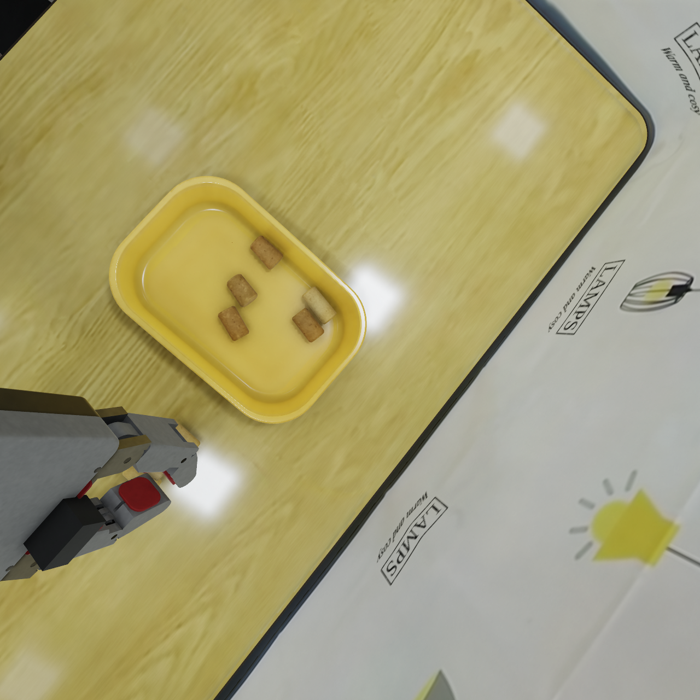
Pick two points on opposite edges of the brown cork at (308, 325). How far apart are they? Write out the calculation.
Physical span ≈ 3.5 cm
Opposite edges: (298, 312), (318, 337)
Apparent span = √((318 - 298)² + (337 - 312)²) = 32 px
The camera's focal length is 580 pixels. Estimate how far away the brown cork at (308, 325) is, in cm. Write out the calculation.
Depth = focal length · physical span / apparent span = 580 · 3.5 / 32 = 63.4 cm
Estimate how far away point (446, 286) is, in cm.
67.8
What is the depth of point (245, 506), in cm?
64.3
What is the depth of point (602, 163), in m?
0.709
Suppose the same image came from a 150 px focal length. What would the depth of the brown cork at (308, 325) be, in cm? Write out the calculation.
Depth = focal length · physical span / apparent span = 150 · 3.5 / 32 = 16.4 cm
